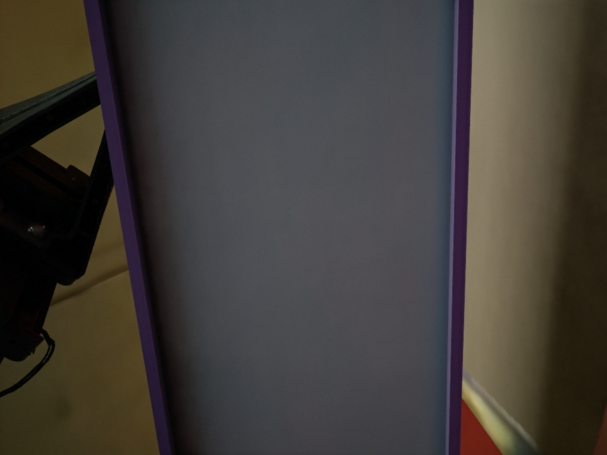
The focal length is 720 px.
Prompt: The spot at pixel (171, 202) — depth in millimetres?
Response: 39

Prompt: Taking the spot at pixel (393, 413) as the closer one, how much farther is the spot at pixel (577, 118) in millimetres?
Response: 152

Prompt: Could you estimate how far the spot at pixel (444, 239) is from the camera in millimetres?
Response: 40

Prompt: Guess how far the spot at pixel (85, 316) is from the lens. (in millimetres)
Response: 577

Prompt: What's the camera depth reading for the spot at pixel (463, 409) in millimetres?
Response: 367

